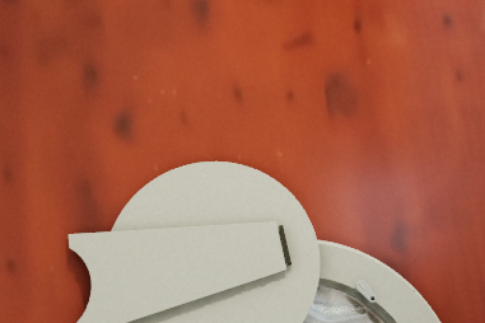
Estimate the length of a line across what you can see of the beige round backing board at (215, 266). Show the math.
Real size ≈ 18.3 cm
Edge pixels: (90, 277), (319, 258)
Apparent size = √((319 - 90)² + (277 - 258)²) = 230 px
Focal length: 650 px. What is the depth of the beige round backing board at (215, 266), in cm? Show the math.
Depth = focal length × real size / apparent size = 650 × 18.3 / 230 = 51.7 cm
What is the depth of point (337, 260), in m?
0.515
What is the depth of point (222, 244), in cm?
51.6
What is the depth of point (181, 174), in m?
0.552
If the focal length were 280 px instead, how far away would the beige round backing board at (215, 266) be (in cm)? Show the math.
Depth = focal length × real size / apparent size = 280 × 18.3 / 230 = 22.3 cm
